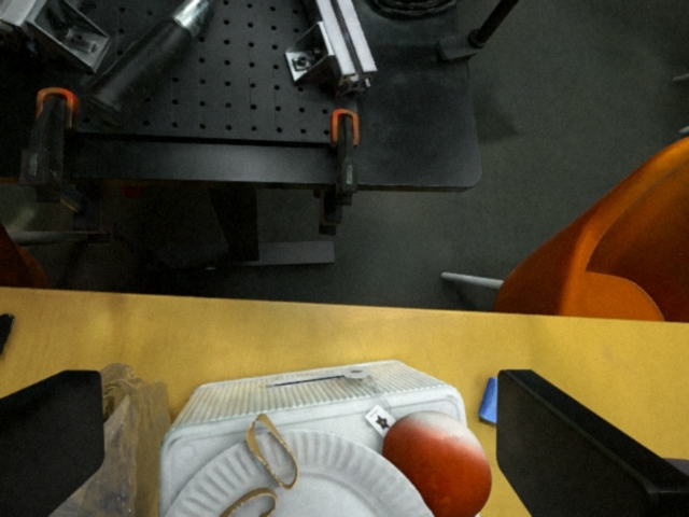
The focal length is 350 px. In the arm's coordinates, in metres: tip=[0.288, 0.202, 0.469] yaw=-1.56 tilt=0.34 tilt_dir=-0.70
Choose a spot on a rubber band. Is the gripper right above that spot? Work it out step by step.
Rubber band: at (267, 421)
Going straight down, the gripper lands at: (271, 342)
Offset right in the picture ≈ -0.007 m
Offset up in the picture ≈ -0.051 m
Picture right, in the arm's axes = (cos(yaw), sin(yaw)) = (cos(-1.56), sin(-1.56)) = (0.011, -1.000)
Picture up, in the arm's axes = (-sin(yaw), cos(yaw)) = (1.000, 0.011)
Move = offset right × picture right + offset up × picture up = -0.007 × (0.011, -1.000) + (-0.051) × (1.000, 0.011) = (-0.051, 0.006) m
New position = tip + move = (0.288, 0.202) + (-0.051, 0.006) = (0.237, 0.208) m
Distance to move = √((-0.051)² + 0.006²) = 0.051 m
Lined up (within 0.02 m)? 0.051 ≥ 0.02, so no
